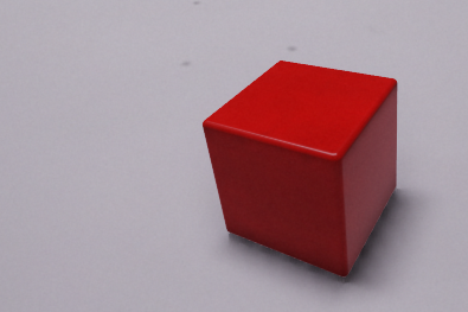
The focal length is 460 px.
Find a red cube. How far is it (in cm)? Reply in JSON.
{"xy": [313, 209], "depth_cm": 11.3}
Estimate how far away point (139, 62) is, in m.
0.260
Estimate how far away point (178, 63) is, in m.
0.253
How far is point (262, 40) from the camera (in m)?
0.270
